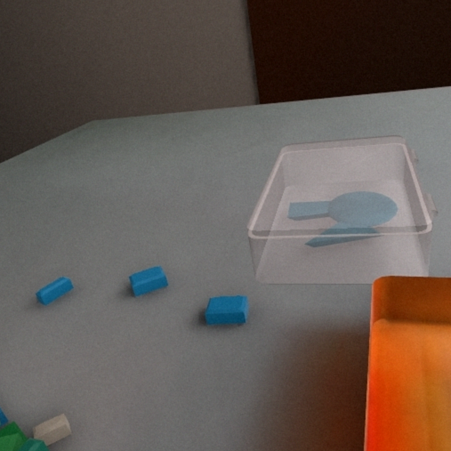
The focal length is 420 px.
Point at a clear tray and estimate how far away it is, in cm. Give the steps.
Position in the image: (366, 219)
Endpoints: (248, 220), (434, 205)
Apparent span = √((434 - 248)² + (220 - 205)²) = 187 px
Actual span ≈ 6.6 cm
Depth = focal length · actual span / apparent span = 420 · 6.6 / 187 = 14.8 cm
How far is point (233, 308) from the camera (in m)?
0.145
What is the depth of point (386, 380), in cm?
11.4
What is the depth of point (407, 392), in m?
0.110
